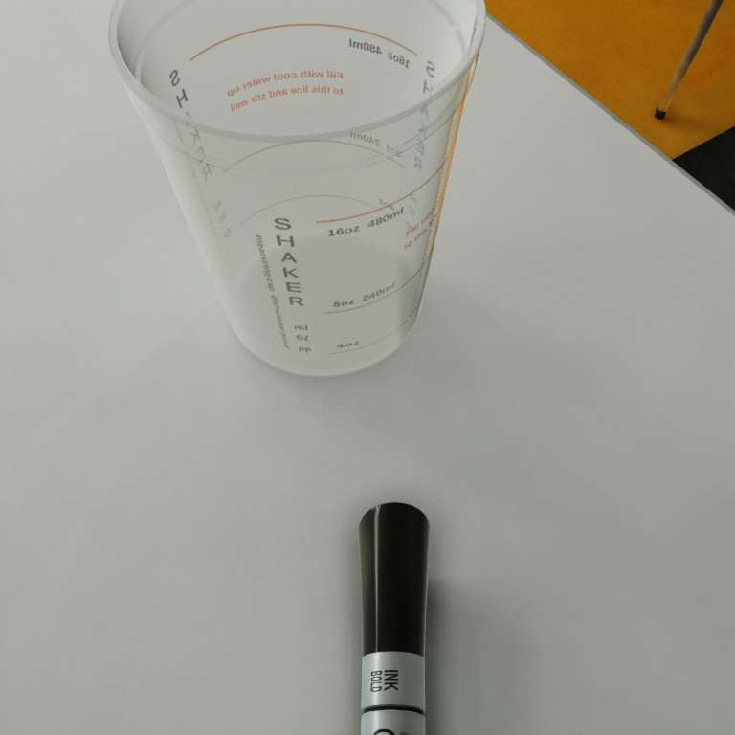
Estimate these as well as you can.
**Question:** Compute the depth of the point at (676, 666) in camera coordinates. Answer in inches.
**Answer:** 8.9 in

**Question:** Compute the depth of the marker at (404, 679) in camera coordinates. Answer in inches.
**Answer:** 8.1 in

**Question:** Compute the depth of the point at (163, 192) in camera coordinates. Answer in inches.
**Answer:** 13.0 in

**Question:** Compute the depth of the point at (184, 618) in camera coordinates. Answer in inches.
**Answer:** 9.3 in

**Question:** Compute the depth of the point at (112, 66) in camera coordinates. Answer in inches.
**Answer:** 14.9 in

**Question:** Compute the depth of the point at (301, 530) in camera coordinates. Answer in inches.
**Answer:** 9.8 in

